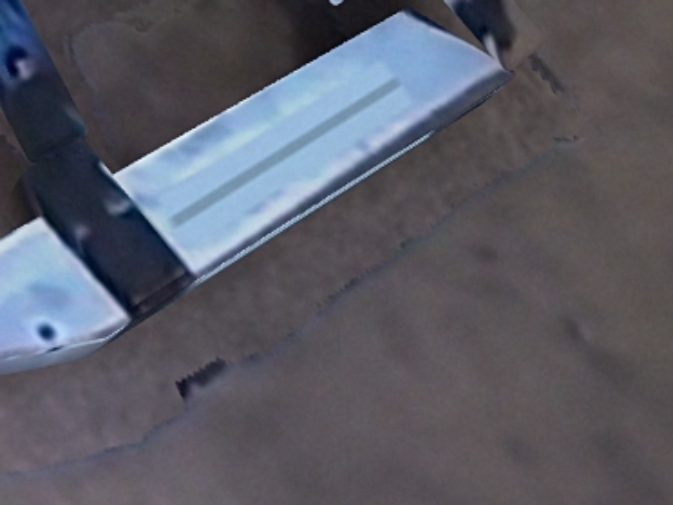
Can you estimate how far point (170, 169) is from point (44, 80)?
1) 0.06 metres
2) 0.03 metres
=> 1) 0.06 metres
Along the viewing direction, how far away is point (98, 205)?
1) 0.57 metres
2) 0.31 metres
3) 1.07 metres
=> 1) 0.57 metres
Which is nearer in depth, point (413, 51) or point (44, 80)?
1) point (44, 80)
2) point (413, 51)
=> 1) point (44, 80)
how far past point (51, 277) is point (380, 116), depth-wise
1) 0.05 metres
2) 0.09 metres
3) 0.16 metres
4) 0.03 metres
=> 2) 0.09 metres
